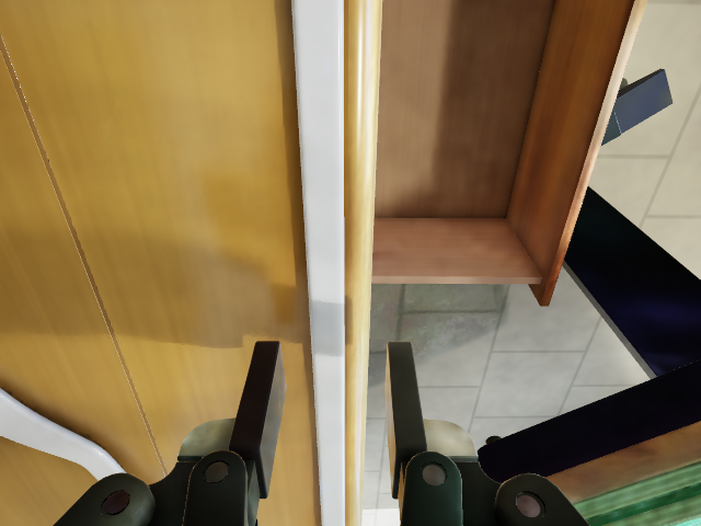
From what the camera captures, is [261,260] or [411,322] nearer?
[261,260]

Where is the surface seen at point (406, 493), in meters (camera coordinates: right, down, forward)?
(0.011, 0.046, 0.090)

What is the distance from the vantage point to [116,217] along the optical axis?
12.6 cm

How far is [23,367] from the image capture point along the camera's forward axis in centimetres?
15.7

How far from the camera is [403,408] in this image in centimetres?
11.1

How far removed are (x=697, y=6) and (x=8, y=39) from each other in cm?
116.7

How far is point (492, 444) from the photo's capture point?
497mm

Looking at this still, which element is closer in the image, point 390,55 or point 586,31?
point 586,31

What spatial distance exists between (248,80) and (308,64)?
1.6 cm

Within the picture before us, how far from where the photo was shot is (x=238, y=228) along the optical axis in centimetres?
12.9

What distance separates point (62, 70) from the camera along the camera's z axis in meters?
0.105

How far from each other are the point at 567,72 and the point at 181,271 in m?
0.486

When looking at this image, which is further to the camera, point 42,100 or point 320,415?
point 320,415

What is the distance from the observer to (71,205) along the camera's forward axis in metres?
0.124

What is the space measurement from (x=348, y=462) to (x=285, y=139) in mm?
142

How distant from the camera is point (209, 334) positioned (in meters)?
0.151

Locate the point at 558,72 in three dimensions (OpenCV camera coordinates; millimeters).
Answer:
(230, -211, 499)
